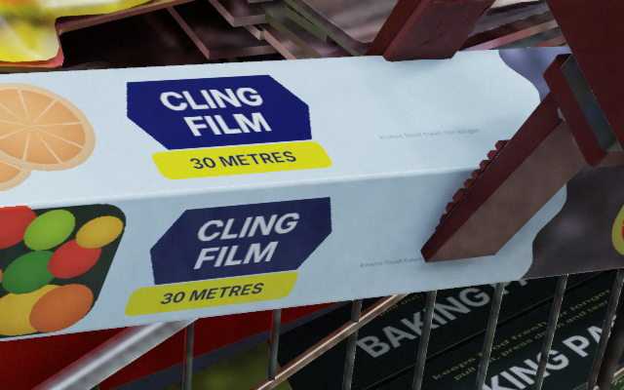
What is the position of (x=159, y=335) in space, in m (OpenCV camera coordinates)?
(-0.042, 0.039, 0.658)

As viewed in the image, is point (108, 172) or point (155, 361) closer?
point (108, 172)

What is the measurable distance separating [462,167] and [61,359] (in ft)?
0.485

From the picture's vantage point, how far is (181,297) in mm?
563

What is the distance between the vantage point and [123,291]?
55.0cm

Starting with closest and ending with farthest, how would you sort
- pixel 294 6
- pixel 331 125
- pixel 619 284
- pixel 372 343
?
pixel 331 125, pixel 294 6, pixel 619 284, pixel 372 343

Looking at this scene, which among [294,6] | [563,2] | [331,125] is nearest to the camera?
[563,2]

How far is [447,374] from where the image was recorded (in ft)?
3.338

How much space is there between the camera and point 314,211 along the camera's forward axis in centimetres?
56.3

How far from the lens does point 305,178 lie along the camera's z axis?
0.554 metres

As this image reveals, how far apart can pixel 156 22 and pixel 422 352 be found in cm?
12.9

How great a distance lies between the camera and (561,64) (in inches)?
20.98

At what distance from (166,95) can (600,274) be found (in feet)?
1.830

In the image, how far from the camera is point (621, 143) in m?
0.512

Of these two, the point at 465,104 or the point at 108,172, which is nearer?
the point at 108,172

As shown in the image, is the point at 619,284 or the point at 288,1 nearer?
the point at 288,1

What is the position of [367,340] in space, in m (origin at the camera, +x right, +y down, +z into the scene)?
(0.024, 0.063, 1.033)

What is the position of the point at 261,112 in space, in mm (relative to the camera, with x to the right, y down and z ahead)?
(-12, -20, 568)

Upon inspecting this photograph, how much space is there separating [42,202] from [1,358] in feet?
0.476

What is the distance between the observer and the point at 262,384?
2.281 ft

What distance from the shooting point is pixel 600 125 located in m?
0.522

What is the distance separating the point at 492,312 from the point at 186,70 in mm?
203

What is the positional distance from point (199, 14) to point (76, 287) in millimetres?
201
